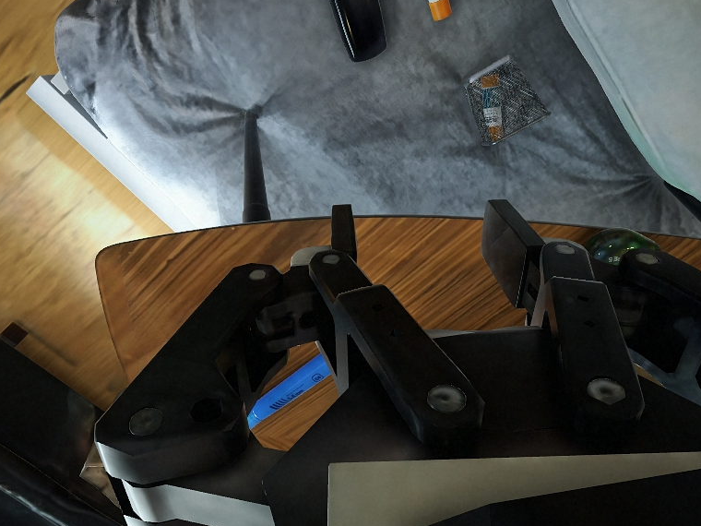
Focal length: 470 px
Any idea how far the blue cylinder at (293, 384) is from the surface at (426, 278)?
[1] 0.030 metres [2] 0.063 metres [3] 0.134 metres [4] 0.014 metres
3
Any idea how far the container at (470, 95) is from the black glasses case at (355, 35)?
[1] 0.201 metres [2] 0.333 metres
1
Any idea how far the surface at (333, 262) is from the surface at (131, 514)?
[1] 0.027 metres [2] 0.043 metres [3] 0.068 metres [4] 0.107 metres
3
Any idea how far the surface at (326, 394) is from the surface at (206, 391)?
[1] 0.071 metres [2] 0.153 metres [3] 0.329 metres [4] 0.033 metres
3
